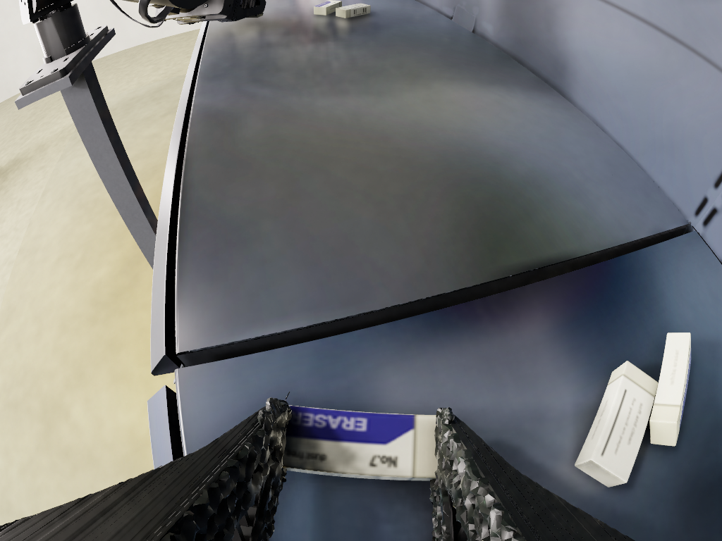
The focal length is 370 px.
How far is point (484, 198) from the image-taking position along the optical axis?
0.171m

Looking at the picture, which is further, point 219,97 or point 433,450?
point 219,97

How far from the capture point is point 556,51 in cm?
25.0

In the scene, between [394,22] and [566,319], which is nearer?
[566,319]

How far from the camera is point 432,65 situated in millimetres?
272

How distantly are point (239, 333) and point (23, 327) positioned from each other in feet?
5.160

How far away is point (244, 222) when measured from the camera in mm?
157

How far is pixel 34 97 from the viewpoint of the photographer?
0.268 metres

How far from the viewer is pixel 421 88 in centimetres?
24.2

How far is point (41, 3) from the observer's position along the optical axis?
226mm

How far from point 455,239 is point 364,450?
0.321 feet

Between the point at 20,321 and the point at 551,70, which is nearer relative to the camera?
the point at 551,70

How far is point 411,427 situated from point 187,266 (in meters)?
0.108

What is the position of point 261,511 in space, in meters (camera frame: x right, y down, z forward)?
(-0.022, 0.054, 0.069)

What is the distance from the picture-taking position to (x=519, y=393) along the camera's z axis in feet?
0.373

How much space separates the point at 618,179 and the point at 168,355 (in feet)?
0.854

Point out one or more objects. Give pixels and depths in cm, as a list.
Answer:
- white eraser (382, 447): 8.7 cm

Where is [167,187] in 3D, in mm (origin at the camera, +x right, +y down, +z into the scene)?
(-111, -48, 191)
